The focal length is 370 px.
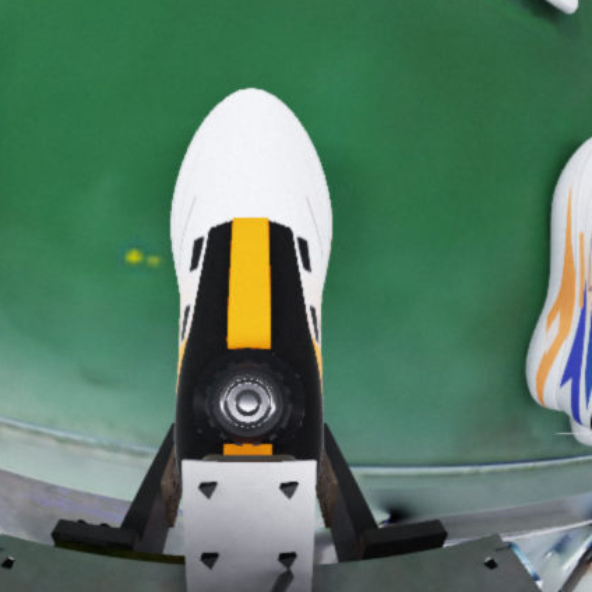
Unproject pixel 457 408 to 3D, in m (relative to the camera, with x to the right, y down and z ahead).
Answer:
(0.151, 0.098, 0.304)

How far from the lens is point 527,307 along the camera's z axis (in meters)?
0.30

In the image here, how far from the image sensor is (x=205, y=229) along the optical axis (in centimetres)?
16.7

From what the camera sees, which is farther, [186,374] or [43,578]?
[186,374]

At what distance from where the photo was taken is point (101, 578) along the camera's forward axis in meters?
0.06

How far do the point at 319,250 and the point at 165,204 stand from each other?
5.02 inches

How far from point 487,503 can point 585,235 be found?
0.875 feet

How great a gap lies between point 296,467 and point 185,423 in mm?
74

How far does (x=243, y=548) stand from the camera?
0.200 ft

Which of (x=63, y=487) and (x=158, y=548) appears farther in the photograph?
(x=63, y=487)

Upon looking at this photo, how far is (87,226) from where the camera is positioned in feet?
0.79

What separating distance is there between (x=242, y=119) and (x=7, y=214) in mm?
214

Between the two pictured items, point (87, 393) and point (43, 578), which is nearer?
point (43, 578)

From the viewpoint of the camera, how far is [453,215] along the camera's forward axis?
0.896 ft

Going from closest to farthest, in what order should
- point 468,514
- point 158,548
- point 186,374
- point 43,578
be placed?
point 43,578, point 158,548, point 186,374, point 468,514

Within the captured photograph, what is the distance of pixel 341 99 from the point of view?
248 mm

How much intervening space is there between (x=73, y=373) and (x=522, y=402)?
42.5 cm

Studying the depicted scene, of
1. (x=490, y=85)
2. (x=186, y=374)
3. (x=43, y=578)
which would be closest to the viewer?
(x=43, y=578)

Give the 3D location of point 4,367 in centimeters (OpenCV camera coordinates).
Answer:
(-25.9, 5.8, 24.8)

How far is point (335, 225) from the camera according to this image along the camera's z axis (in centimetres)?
26.4

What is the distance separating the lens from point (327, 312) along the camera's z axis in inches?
10.79

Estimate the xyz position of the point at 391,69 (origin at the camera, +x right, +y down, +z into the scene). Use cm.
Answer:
(8.0, -18.1, 24.8)

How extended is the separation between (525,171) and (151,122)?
1.023 feet
